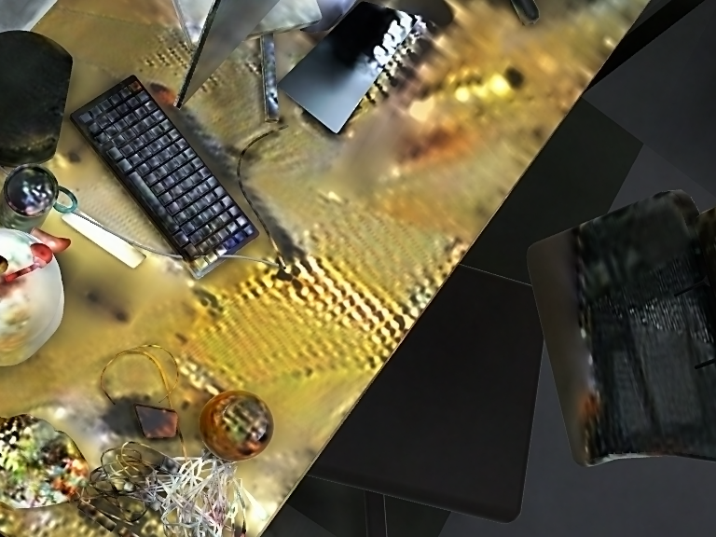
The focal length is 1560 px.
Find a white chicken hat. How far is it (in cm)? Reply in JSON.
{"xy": [11, 319], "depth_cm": 215.8}
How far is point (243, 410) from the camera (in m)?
2.31
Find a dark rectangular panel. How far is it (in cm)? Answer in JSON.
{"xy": [370, 44], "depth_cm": 265.0}
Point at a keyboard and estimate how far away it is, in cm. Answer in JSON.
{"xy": [189, 223], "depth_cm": 242.4}
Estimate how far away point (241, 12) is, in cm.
225.7
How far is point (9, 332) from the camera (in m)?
2.18
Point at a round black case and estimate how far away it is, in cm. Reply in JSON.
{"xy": [22, 74], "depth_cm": 235.9}
